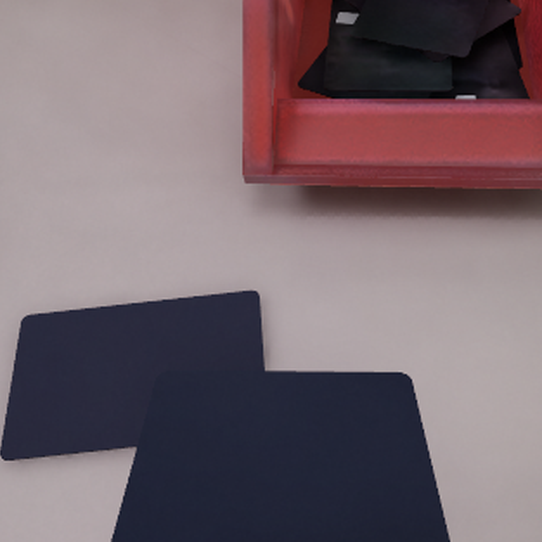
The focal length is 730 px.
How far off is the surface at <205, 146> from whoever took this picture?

309 mm

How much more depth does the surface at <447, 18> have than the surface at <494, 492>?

104 mm

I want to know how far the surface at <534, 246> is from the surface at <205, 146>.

139 mm

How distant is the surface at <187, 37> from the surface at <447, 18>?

123 mm

